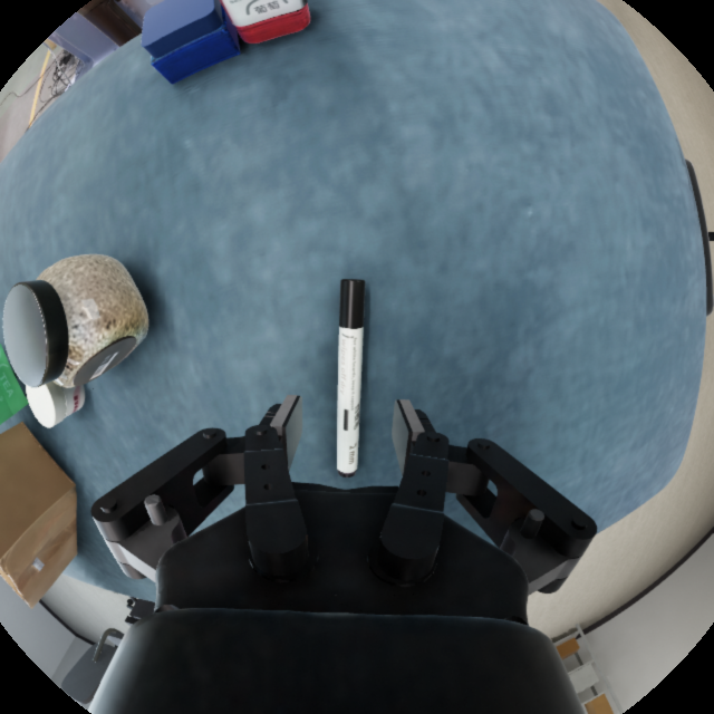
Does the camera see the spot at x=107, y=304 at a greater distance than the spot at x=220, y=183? No
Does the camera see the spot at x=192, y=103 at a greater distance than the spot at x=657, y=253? No
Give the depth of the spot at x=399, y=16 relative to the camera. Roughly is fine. 14 cm
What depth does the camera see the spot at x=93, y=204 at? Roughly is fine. 18 cm
